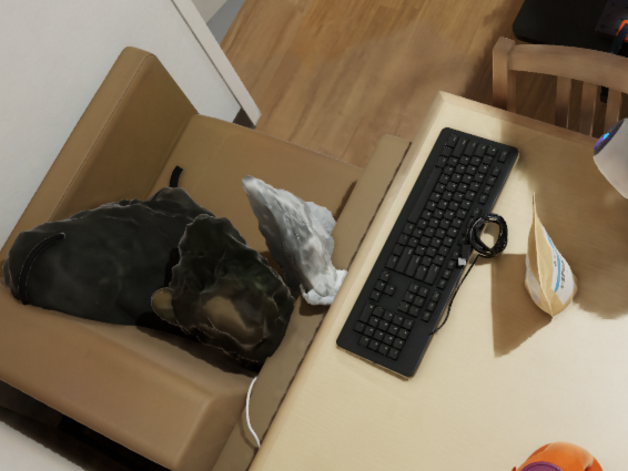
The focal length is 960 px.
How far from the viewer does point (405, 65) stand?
9.032 feet

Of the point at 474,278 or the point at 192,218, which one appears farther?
the point at 192,218

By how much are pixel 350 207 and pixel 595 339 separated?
53.1cm

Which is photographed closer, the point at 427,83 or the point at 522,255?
the point at 522,255

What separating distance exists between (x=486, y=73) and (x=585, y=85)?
3.252 ft

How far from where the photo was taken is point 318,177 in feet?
7.181

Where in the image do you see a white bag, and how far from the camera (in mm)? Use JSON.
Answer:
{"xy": [284, 218], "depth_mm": 1797}

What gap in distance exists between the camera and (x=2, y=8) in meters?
1.794

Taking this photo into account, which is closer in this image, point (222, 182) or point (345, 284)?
point (345, 284)

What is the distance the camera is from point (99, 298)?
1.827 m

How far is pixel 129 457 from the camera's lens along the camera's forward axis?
99.32 inches

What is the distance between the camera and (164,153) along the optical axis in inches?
91.75

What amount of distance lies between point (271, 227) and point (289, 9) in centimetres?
128.8

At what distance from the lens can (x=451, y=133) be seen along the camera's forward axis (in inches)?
69.04

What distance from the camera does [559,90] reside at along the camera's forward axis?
174.3 centimetres

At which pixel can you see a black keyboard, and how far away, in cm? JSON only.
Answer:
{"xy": [393, 287], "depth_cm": 166.5}

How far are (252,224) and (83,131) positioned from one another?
0.430 metres

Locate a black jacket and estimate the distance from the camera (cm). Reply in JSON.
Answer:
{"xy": [239, 282], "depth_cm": 172.9}

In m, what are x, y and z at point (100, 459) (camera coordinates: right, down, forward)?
(-0.493, 0.517, 2.214)

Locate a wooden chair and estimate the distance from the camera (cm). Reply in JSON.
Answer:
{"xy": [510, 54], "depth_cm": 169.2}

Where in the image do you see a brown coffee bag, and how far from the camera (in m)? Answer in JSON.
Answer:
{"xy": [555, 277], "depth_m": 1.484}

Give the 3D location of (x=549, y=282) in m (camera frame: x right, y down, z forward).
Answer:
(0.355, 0.070, 1.464)
